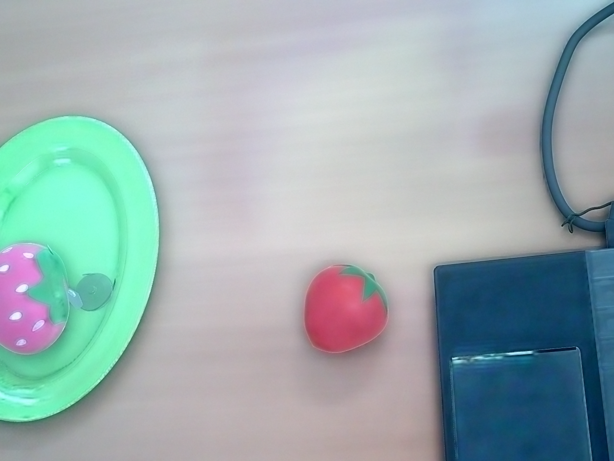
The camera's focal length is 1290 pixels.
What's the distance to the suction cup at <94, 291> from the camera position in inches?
34.0

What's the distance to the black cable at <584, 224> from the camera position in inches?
31.8

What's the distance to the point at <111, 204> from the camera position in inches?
35.2

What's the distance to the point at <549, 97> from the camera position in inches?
33.4

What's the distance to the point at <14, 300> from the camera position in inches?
32.7

